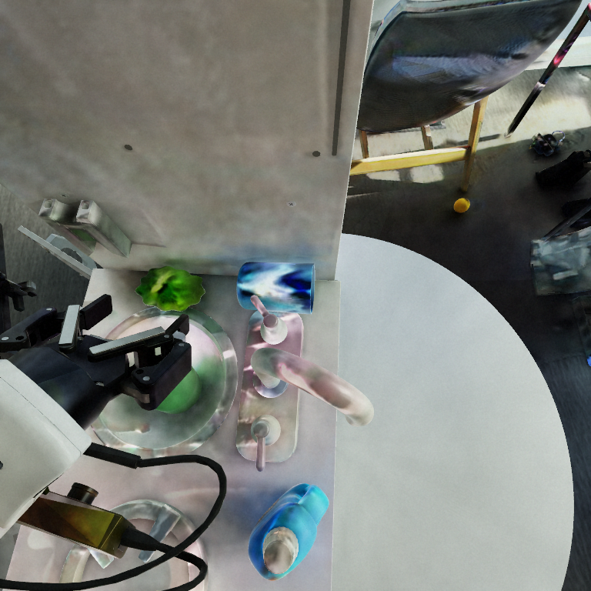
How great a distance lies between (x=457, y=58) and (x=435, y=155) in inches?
26.11

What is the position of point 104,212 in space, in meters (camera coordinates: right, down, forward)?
(-0.170, -0.074, 0.337)

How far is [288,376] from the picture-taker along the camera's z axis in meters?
0.248

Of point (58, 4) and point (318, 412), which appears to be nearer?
point (58, 4)

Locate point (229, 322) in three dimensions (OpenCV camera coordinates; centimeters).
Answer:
(-7.5, 3.0, 43.1)

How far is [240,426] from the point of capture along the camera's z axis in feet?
1.233

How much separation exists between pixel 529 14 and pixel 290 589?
1308 mm

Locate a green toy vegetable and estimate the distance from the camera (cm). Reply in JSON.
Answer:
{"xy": [168, 286], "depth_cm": 41.2}

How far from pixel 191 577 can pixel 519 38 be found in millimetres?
1396

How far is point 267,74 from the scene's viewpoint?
0.645ft

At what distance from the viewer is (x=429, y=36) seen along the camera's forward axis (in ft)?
3.271

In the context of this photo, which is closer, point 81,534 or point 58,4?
point 58,4

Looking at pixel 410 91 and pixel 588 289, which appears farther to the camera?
pixel 588 289

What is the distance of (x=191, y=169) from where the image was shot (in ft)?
0.897

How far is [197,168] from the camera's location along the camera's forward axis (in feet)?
0.891

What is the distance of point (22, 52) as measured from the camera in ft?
0.640

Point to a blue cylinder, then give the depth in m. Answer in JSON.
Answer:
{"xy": [292, 298], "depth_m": 0.380}

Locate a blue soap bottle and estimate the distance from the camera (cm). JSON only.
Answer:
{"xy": [296, 513], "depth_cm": 27.6}

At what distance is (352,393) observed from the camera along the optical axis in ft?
0.814

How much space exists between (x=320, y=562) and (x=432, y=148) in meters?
1.780
